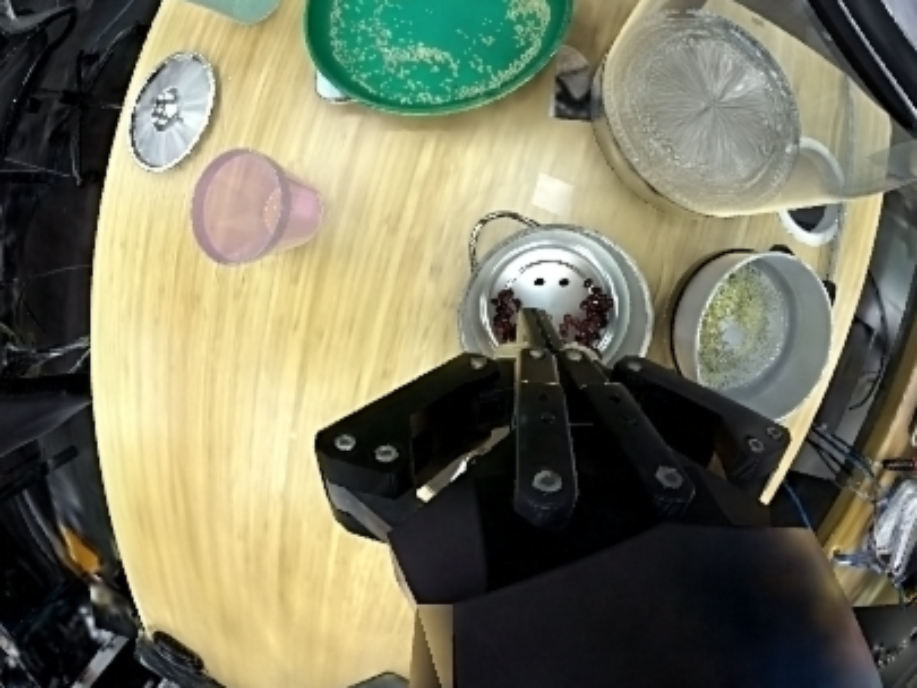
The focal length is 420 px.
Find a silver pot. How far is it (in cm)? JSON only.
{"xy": [517, 254], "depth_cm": 29.4}
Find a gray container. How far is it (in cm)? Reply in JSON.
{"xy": [791, 356], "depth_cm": 28.2}
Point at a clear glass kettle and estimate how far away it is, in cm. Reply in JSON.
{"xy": [723, 98], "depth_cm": 12.2}
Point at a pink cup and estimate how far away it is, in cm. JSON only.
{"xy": [284, 213], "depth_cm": 22.4}
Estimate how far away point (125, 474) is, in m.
0.382
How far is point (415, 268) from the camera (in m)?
0.306
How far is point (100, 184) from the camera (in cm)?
107.4
